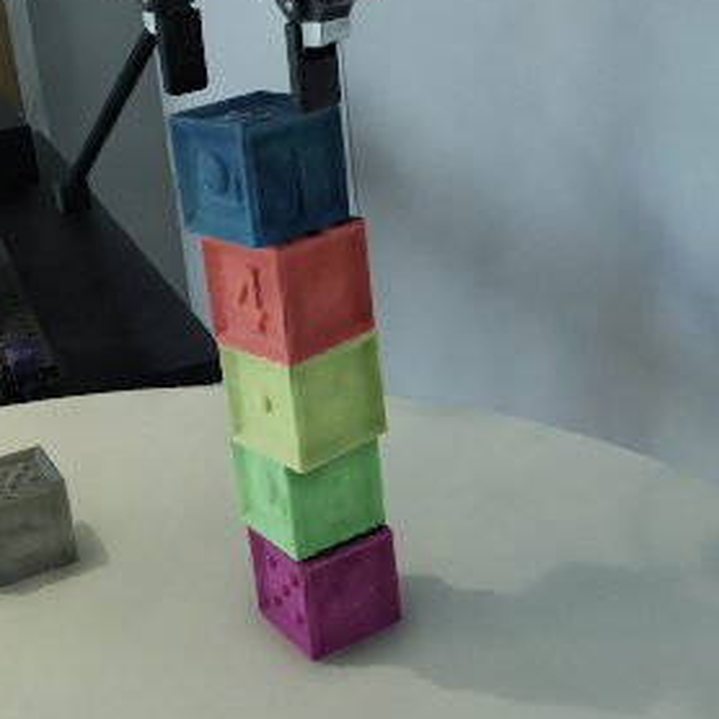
Looking through the camera, the point at (627, 459) is about 775 mm away.
Of the red cube at (329, 296) and the point at (6, 246), the more distant from the viewpoint is the point at (6, 246).
The scene depth at the yellow cube at (321, 425) is 565 mm.
The z-distance from the camera to the magenta cube at (360, 596) is 620 mm.
Measured from the camera, the closer of the point at (239, 223) and the point at (81, 280) is the point at (239, 223).
In the depth comparison of the point at (53, 360) and the point at (130, 500), the closer one is the point at (130, 500).
In camera coordinates, the point at (345, 469) has a depth of 600 mm.
